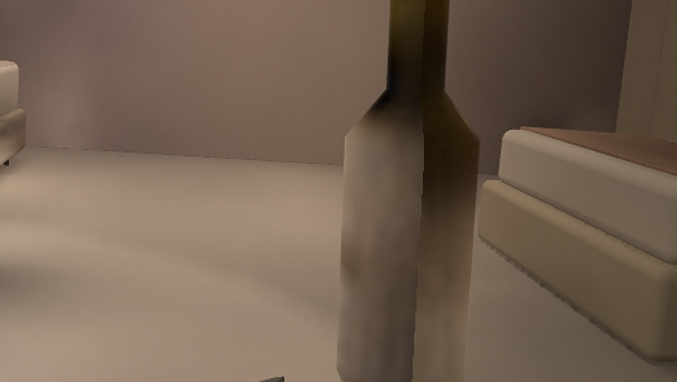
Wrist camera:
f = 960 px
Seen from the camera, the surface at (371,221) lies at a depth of 0.189 meters.
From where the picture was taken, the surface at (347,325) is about 0.198 meters away.
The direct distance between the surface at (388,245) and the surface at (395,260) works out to 0.003 meters.
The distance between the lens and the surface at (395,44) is 0.189 meters.
